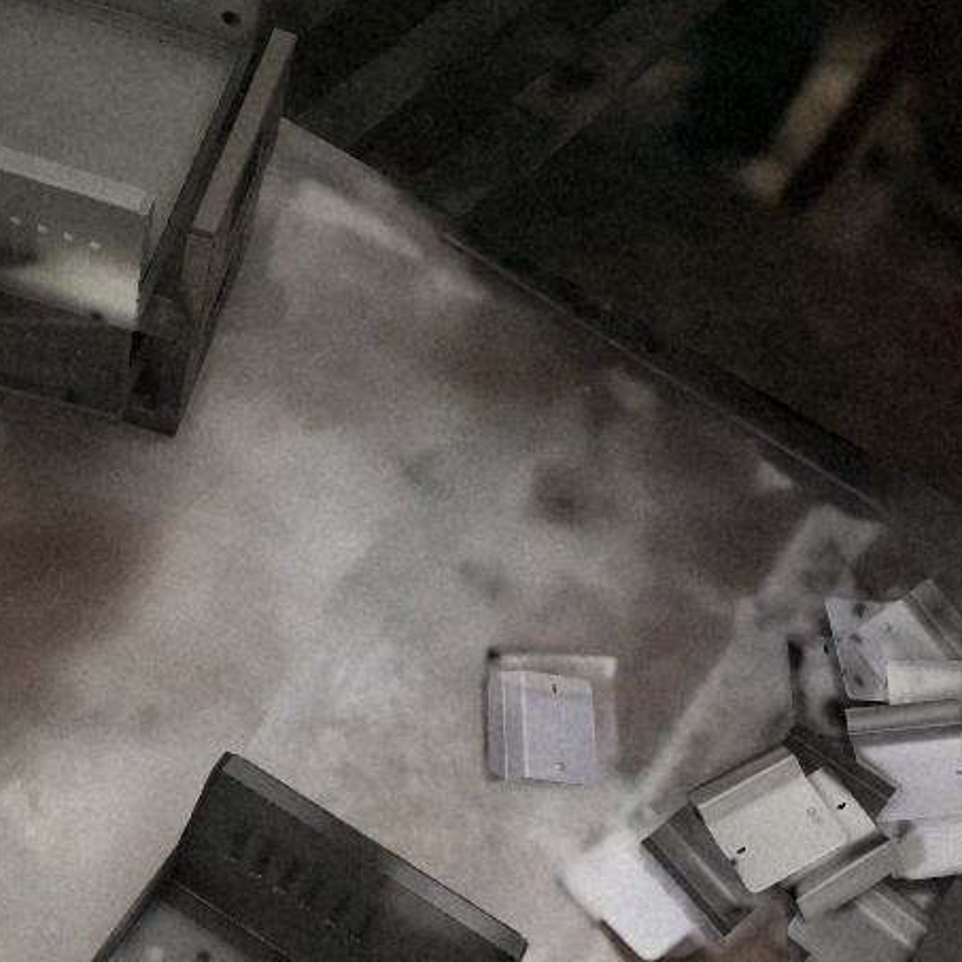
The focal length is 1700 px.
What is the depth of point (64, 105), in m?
0.932
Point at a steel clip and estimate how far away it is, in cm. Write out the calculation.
Position in the image: (916, 754)
Edge pixels: (909, 703), (921, 817)
Apparent size = √((921 - 909)² + (817 - 703)²) = 115 px
Physical size ≈ 6.1 cm
Distance = focal length × physical size / apparent size = 1700 × 6.1 / 115 = 90.2 cm
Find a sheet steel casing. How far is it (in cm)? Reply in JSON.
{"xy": [32, 71], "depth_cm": 94.2}
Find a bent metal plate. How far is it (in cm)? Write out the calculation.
Position in the image: (784, 835)
Edge pixels: (734, 767), (800, 868)
Apparent size = √((800 - 734)² + (868 - 767)²) = 121 px
Physical size ≈ 6.0 cm
Distance = focal length × physical size / apparent size = 1700 × 6.0 / 121 = 84.3 cm
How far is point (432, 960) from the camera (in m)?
0.743
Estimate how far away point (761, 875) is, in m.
0.867
